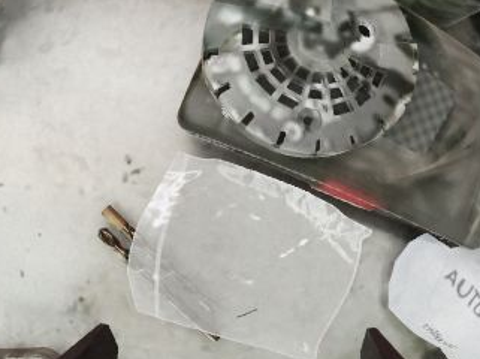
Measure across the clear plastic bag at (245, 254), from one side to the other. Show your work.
Physical span ≈ 11.2 cm
Edges: (218, 336), (271, 178)
Apparent span = √((271 − 218)² + (336 − 178)²) = 167 px
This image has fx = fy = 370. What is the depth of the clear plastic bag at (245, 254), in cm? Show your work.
Depth = focal length × physical span ÷ apparent span = 370 × 11.2 ÷ 167 = 24.8 cm
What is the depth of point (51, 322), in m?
0.235
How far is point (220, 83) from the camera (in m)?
0.154
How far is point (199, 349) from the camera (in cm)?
25.5
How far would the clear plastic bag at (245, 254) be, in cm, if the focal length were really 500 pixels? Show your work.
Depth = focal length × physical span ÷ apparent span = 500 × 11.2 ÷ 167 = 33.5 cm
